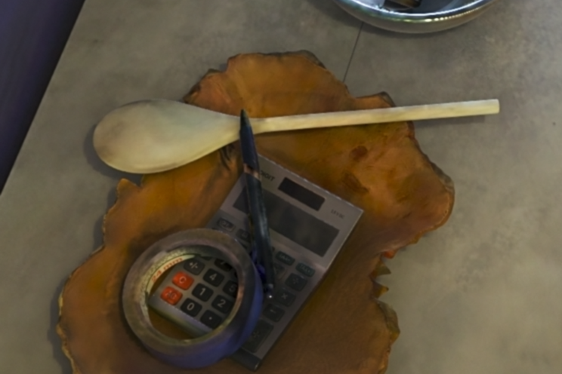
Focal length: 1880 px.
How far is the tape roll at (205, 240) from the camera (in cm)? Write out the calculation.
Real size ≈ 9.5 cm
Edges: (136, 336), (251, 259)
Size in the image = sqrt((251 - 136)^2 + (336 - 259)^2) = 138 px
Distance = focal length * real size / size in the image = 1880 * 9.5 / 138 = 129.4 cm
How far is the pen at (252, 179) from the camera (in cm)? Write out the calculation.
Real size ≈ 14.3 cm
Edges: (243, 109), (267, 298)
Size in the image = sqrt((267 - 243)^2 + (298 - 109)^2) = 191 px
Distance = focal length * real size / size in the image = 1880 * 14.3 / 191 = 140.8 cm
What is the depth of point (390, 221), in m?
1.372
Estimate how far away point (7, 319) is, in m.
1.364
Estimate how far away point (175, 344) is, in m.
1.298
